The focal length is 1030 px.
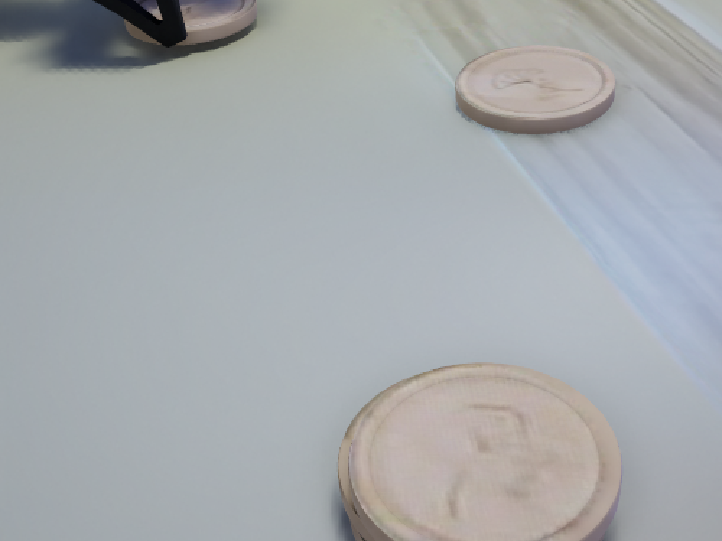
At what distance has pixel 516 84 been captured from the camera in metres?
0.512

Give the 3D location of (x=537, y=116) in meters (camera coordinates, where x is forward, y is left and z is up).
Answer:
(0.484, -0.083, 0.073)

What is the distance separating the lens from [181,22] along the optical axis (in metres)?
0.573

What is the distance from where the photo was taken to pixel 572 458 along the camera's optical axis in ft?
0.967

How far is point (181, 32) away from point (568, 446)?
0.370 m

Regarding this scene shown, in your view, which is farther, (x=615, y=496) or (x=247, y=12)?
(x=247, y=12)

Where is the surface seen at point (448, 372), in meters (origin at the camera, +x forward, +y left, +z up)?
(0.326, -0.028, -0.033)

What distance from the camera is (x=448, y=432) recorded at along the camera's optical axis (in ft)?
1.007

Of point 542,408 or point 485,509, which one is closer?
point 485,509

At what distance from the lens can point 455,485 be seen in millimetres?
291

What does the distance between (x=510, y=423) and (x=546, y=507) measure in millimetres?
33

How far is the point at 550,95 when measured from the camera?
1.641 ft

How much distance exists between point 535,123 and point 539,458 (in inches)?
8.91

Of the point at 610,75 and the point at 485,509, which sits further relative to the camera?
the point at 610,75

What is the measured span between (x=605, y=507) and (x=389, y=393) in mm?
76

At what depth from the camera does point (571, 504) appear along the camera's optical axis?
0.282 meters

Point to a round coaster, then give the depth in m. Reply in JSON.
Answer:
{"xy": [199, 10], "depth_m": 0.606}

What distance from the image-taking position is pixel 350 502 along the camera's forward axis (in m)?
0.299
